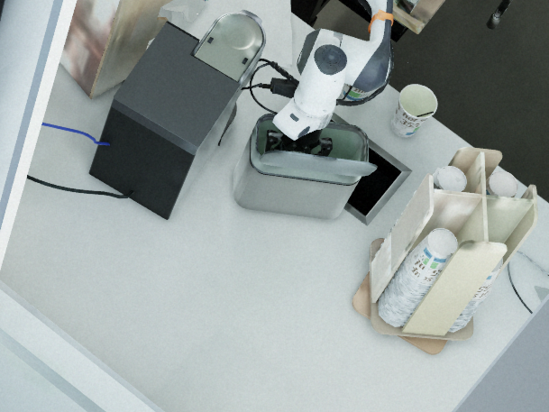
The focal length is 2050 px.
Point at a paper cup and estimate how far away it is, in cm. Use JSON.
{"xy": [403, 118], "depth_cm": 454.5}
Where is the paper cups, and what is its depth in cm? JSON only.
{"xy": [398, 313], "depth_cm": 427.6}
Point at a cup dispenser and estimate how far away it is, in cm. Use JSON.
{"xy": [498, 224], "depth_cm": 412.3}
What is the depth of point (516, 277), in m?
4.497
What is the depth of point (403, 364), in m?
4.333
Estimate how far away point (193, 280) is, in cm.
432.7
